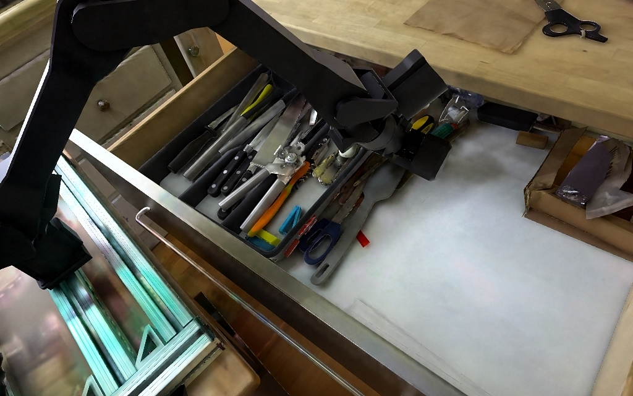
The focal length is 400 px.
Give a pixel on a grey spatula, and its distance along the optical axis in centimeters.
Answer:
(382, 176), 66.5 centimeters

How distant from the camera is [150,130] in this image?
2.426 feet

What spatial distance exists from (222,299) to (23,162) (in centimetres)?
106.1

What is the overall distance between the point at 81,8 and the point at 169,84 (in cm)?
110.7

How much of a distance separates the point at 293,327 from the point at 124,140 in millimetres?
448

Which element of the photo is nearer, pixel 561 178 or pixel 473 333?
pixel 473 333

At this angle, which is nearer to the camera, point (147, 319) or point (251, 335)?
point (147, 319)

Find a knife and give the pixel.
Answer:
[222, 177]

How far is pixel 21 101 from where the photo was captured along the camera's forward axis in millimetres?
994

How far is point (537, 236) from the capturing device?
55.9cm

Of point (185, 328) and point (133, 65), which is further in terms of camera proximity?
point (133, 65)

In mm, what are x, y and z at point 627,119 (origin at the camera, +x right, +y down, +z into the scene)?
(328, -83, 417)

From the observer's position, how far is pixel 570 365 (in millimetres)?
459

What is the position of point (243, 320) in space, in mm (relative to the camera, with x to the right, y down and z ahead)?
(-244, 406, 1315)

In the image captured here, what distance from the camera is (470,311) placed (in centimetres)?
51.5

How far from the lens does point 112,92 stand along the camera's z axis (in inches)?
45.88

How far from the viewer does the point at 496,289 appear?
1.726 feet

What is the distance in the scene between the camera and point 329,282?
22.64 inches

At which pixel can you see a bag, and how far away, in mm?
[608,196], 507 mm

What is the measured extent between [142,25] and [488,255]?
500 mm
